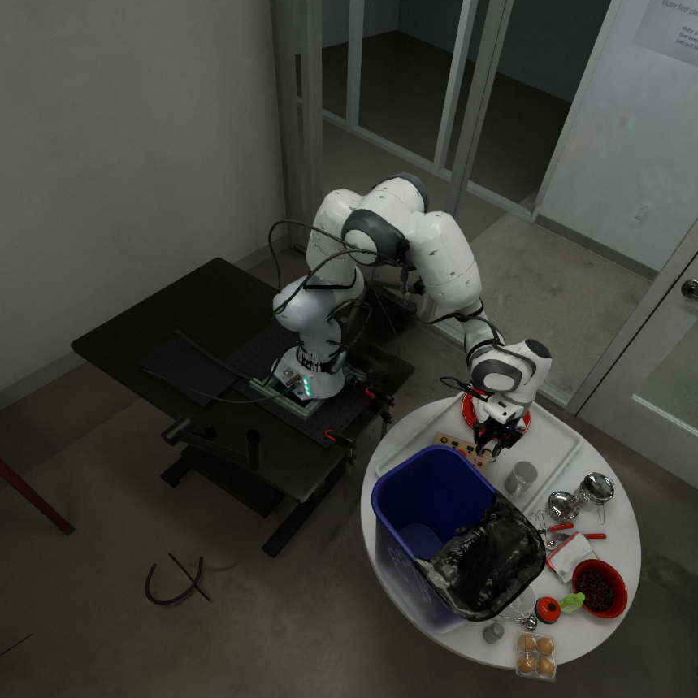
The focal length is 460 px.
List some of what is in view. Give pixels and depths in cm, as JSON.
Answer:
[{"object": "egg carton", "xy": [541, 645], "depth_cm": 101.7}, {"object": "red bowl", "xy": [604, 578], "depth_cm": 117.5}, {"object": "black trash bag", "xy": [503, 569], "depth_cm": 89.0}]

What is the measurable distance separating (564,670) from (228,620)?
137.6 cm

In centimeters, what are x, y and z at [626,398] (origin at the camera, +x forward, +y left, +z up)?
(222.2, -147.2, -26.1)

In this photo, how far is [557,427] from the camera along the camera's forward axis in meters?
1.56

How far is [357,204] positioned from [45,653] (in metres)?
1.93

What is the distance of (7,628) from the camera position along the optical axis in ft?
5.77

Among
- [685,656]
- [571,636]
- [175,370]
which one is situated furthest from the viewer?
[685,656]

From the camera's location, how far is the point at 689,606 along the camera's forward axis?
1780 mm

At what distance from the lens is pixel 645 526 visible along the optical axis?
6.721 feet

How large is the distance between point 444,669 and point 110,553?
1.44m

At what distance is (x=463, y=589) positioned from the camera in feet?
2.79

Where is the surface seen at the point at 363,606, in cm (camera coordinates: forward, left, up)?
(179.7, -6.5, -108.0)

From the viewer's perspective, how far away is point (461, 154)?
219.3 cm

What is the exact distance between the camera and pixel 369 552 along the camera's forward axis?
1252 millimetres

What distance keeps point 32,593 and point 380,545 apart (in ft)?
5.13

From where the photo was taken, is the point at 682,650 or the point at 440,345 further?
the point at 440,345

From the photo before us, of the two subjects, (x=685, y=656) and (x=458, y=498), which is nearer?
(x=458, y=498)

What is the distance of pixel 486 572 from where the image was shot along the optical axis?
2.881ft
